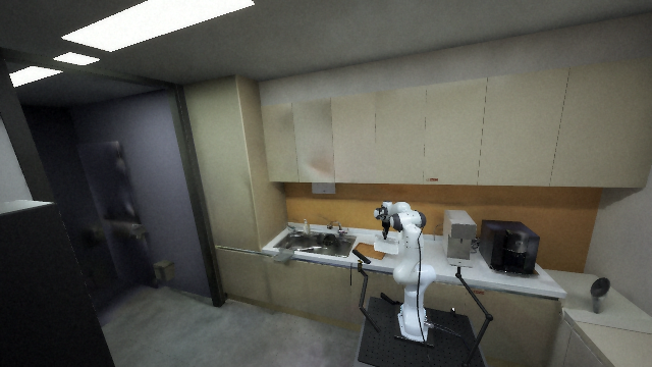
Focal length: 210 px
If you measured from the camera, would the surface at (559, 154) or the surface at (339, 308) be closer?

The surface at (559, 154)

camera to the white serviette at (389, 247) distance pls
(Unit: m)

1.9 meters

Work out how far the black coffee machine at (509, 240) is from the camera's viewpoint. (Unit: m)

1.6 meters

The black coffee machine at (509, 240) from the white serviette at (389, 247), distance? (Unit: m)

0.9 meters

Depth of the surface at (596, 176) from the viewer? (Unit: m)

1.5 meters

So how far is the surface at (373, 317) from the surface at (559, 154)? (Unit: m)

1.8 meters

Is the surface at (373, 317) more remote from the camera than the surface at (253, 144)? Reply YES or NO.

NO

